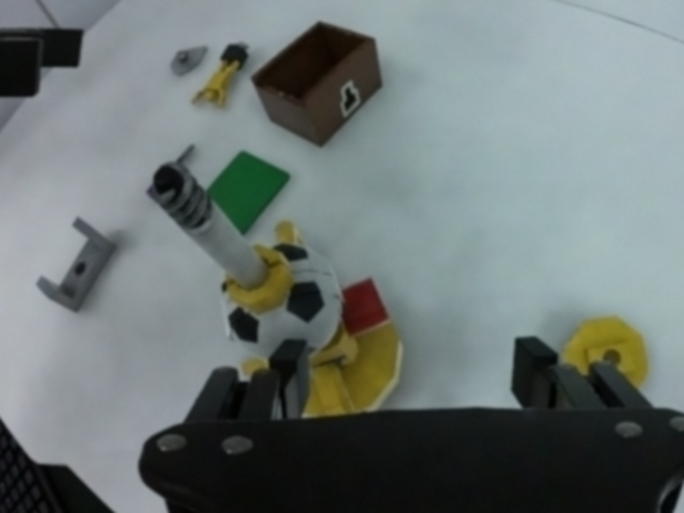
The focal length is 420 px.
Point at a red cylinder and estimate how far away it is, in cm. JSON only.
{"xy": [366, 318], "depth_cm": 17.1}
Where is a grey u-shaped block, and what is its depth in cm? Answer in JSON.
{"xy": [86, 270], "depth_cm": 26.9}
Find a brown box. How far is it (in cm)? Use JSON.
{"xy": [308, 111], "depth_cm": 27.5}
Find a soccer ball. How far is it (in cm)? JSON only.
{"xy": [288, 258], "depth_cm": 13.6}
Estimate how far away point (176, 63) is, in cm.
38.5
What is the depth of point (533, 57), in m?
0.337
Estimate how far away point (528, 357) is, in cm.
10.7
